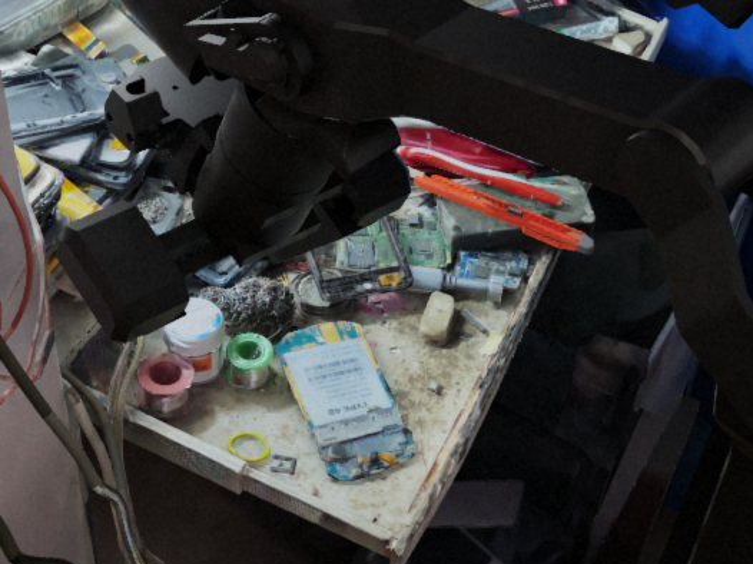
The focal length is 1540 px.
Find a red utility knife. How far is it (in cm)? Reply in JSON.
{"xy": [443, 186], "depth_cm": 105.9}
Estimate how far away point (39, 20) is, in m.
1.044
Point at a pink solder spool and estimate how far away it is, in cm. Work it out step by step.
Position in the image: (159, 370)
Edge pixels: (165, 352), (165, 419)
Span in the image = 419 - 352 = 67 px
Actual span ≈ 4.2 cm
Depth = focal length × actual span / span in the image = 1540 × 4.2 / 67 = 96.5 cm
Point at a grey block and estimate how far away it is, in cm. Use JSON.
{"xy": [464, 228], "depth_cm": 104.8}
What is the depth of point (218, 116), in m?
0.738
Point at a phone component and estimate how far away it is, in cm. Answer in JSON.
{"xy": [327, 380], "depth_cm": 97.2}
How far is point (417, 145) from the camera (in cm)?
109.8
